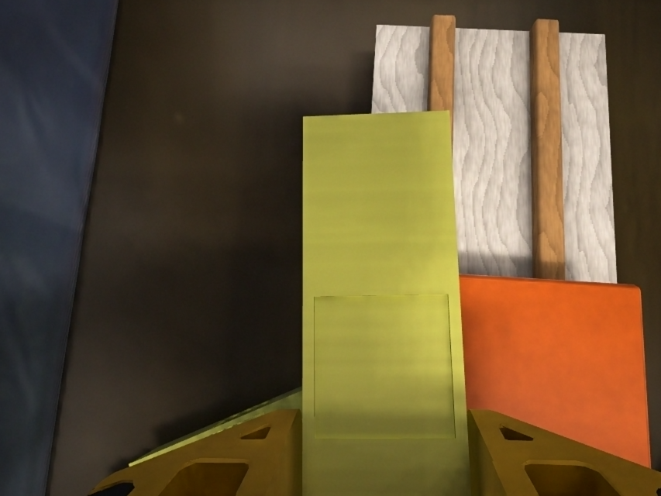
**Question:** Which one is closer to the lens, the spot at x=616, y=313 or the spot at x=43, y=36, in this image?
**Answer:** the spot at x=616, y=313

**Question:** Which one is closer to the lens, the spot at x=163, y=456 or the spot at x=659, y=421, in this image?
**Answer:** the spot at x=163, y=456

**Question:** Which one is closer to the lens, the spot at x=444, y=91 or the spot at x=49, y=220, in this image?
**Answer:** the spot at x=444, y=91

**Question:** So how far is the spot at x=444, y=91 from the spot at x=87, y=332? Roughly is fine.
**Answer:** around 21 centimeters

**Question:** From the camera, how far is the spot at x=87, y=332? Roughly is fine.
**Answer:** around 24 centimeters

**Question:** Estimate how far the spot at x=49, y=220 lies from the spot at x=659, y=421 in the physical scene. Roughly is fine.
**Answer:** around 32 centimeters

